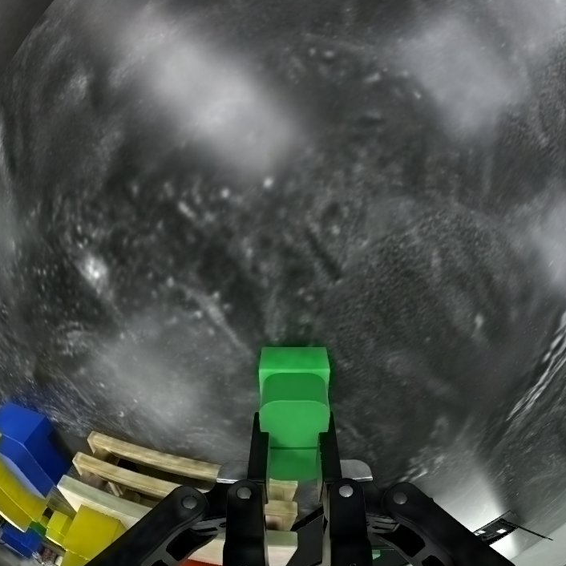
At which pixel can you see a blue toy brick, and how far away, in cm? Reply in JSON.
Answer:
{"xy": [33, 445], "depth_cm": 15.2}

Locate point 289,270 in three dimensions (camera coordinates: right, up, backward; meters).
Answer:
(0.003, 0.005, -0.127)

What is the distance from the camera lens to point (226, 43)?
0.09 meters

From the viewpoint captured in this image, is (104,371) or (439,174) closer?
(439,174)

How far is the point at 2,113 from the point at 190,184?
14.2 centimetres

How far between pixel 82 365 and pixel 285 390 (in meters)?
0.13

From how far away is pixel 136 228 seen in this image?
0.12m

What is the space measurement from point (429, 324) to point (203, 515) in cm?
13.0

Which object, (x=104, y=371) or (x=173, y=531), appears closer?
(x=173, y=531)

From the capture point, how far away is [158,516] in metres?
0.07

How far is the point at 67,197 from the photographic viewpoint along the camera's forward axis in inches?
4.55

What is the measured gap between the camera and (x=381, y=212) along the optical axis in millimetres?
117

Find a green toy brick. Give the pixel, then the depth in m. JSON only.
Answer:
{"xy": [280, 368], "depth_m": 0.123}

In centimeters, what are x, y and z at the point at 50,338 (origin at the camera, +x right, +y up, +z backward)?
(-15.0, -3.7, -14.6)

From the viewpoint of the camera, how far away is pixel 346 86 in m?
0.10

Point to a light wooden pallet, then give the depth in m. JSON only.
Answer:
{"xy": [93, 471], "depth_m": 0.145}

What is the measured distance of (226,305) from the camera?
13.3cm

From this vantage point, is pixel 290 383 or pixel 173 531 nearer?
pixel 173 531

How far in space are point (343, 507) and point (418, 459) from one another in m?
0.14

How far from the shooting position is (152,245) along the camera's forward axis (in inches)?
4.88
